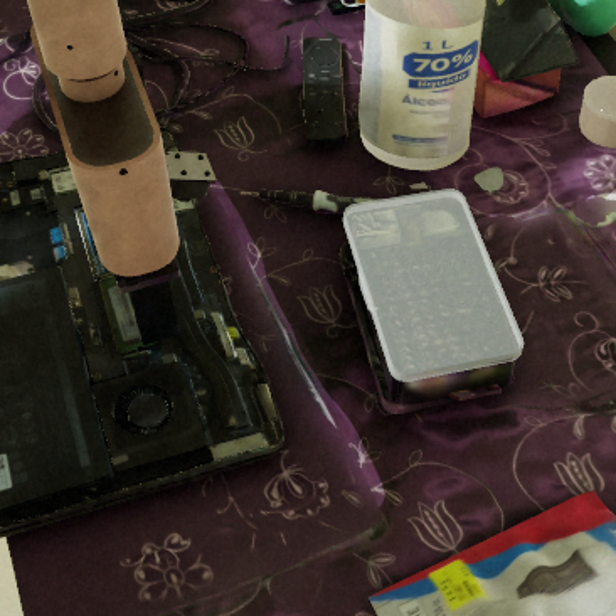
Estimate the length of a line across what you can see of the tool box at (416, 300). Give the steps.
True span: about 10.7 cm
Edges: (356, 318), (497, 277)
Span in pixels = sqrt((497 - 356)^2 + (318 - 277)^2) = 147 px
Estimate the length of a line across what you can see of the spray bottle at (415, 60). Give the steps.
True span: about 8.9 cm
Edges: (363, 55), (477, 67)
Span in pixels = sqrt((477 - 363)^2 + (67 - 55)^2) = 115 px
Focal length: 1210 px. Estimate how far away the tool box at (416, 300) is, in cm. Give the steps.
Depth = focal length * true span / span in pixels = 1210 * 10.7 / 147 = 88.1 cm
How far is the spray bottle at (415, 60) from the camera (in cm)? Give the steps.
Depth = focal length * true span / span in pixels = 1210 * 8.9 / 115 = 93.6 cm
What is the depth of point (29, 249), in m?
0.900
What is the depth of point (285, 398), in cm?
83.5
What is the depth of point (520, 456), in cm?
81.1
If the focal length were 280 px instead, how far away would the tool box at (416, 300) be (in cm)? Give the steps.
Depth = focal length * true span / span in pixels = 280 * 10.7 / 147 = 20.4 cm
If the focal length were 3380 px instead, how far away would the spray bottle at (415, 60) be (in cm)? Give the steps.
Depth = focal length * true span / span in pixels = 3380 * 8.9 / 115 = 261.6 cm
